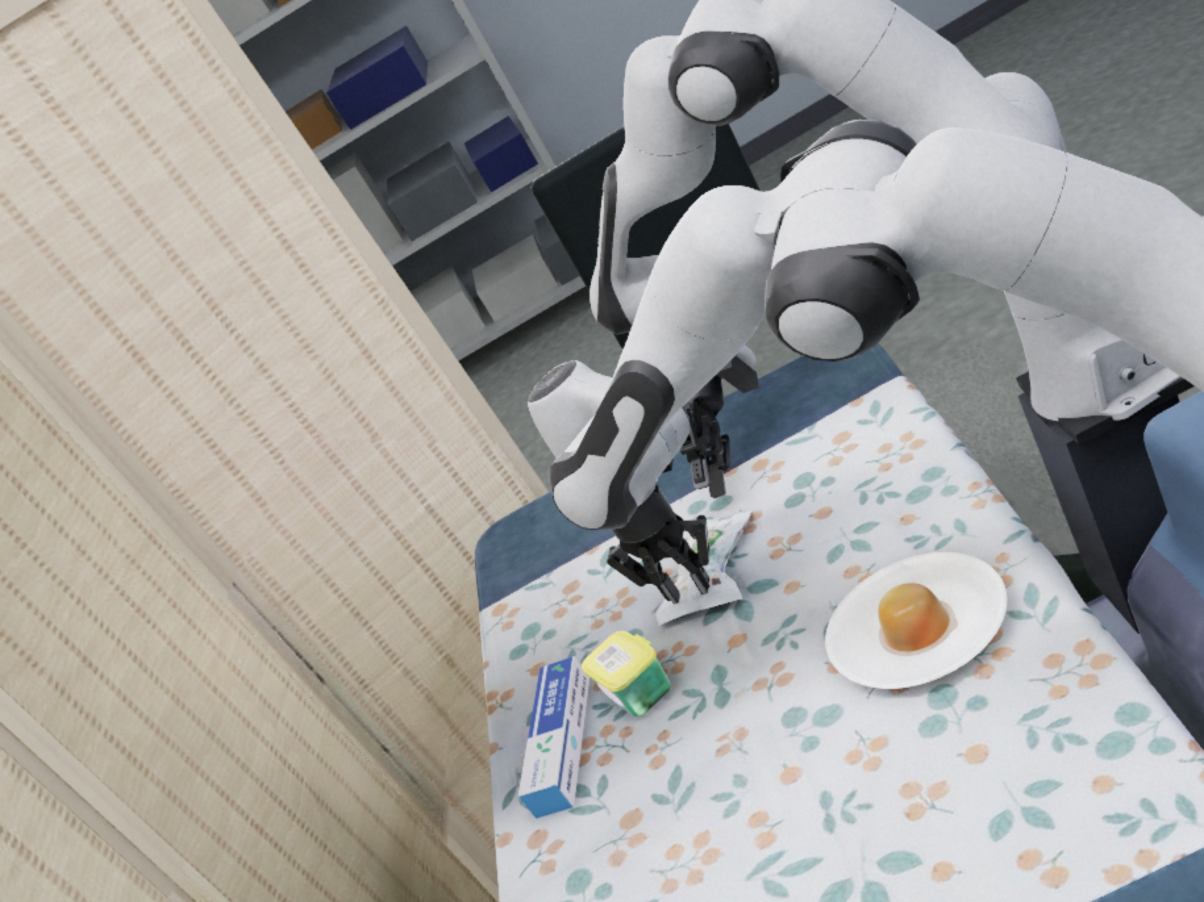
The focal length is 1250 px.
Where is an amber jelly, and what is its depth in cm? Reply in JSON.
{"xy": [905, 625], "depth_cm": 133.8}
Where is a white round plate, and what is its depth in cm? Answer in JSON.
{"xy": [866, 658], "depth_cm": 138.1}
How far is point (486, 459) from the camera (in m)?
2.106
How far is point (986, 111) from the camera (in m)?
1.305
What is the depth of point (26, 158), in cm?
164.8
